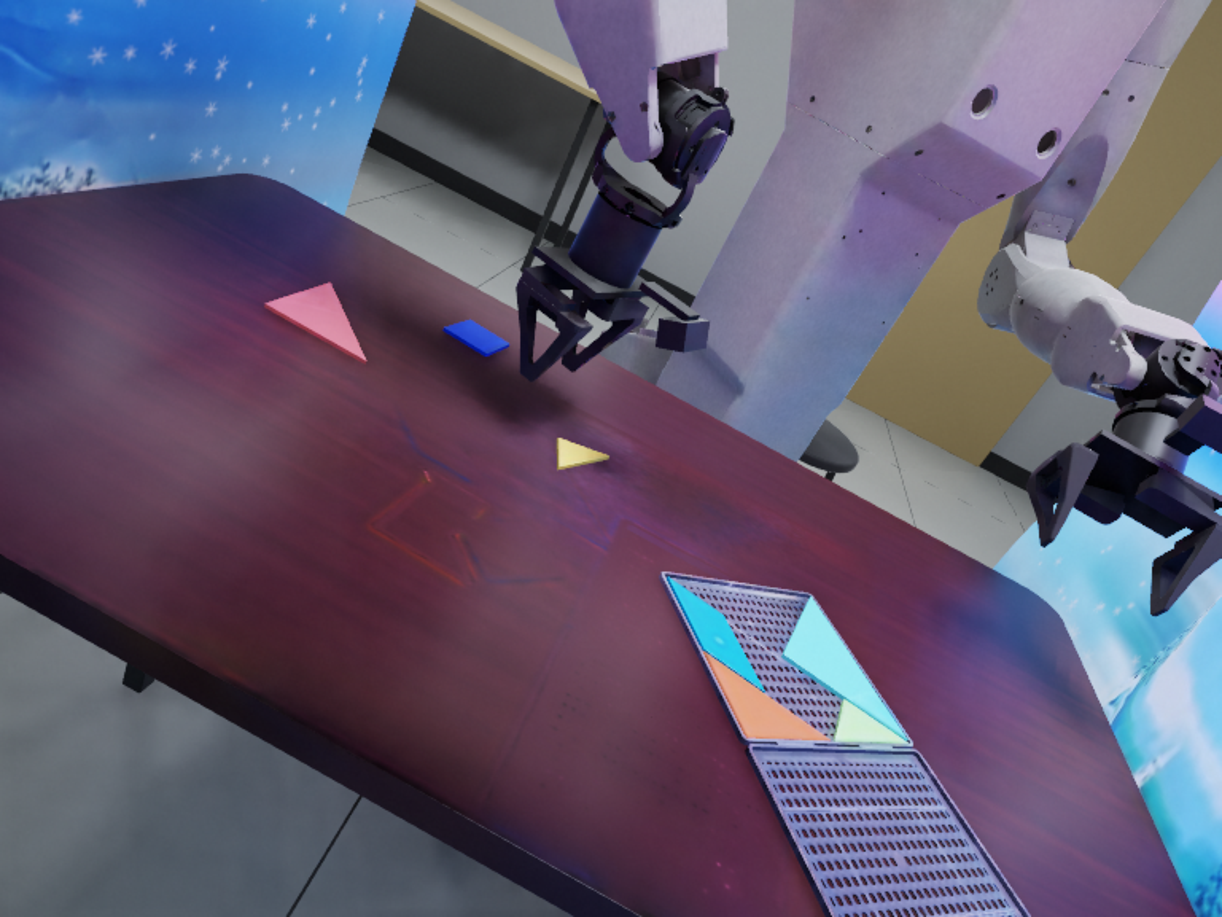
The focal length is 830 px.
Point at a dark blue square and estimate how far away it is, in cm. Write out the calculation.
Pixel: (471, 330)
Edge pixels: (455, 324), (499, 351)
Size in pixels = √((499 - 455)² + (351 - 324)²) = 52 px
Actual size ≈ 5.1 cm
Depth = focal length × actual size / size in pixels = 830 × 5.1 / 52 = 81.4 cm
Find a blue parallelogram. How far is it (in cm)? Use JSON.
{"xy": [702, 620], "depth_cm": 57.3}
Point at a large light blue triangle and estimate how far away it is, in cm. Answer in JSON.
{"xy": [823, 647], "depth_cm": 61.2}
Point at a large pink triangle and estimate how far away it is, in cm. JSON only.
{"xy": [330, 316], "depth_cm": 70.5}
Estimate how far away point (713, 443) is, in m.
0.849
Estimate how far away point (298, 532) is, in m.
0.478
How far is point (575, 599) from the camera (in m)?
0.539
